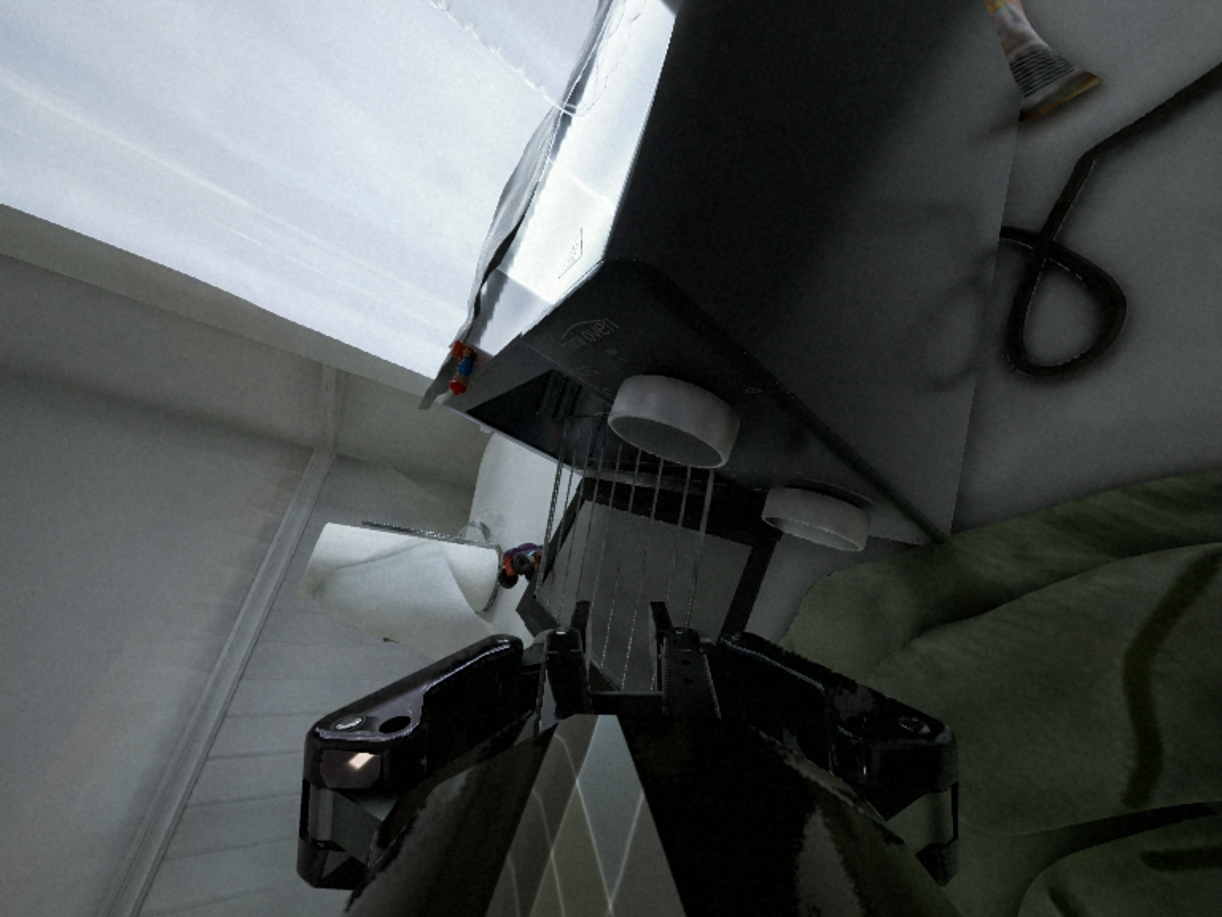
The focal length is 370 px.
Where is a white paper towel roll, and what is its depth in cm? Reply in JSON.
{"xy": [390, 567], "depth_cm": 57.5}
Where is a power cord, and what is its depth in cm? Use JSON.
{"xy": [1027, 285], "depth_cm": 17.4}
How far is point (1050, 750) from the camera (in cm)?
10.6
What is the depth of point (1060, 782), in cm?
10.5
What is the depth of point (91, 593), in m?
0.910
